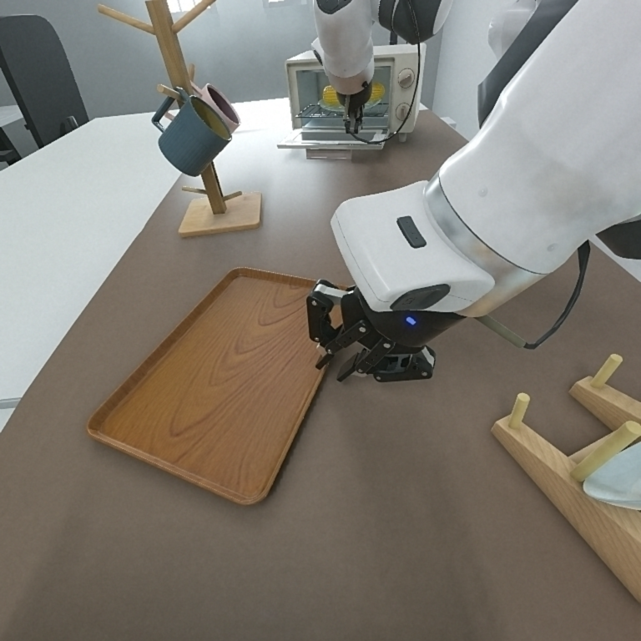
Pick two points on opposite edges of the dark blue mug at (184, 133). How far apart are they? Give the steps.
True size ≈ 11.5 cm
Opposite edges: (164, 156), (210, 106)
Size in the image = sqrt((210 - 164)^2 + (156 - 106)^2) = 68 px
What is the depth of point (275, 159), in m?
0.932
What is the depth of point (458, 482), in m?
0.291
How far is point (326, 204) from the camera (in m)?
0.706
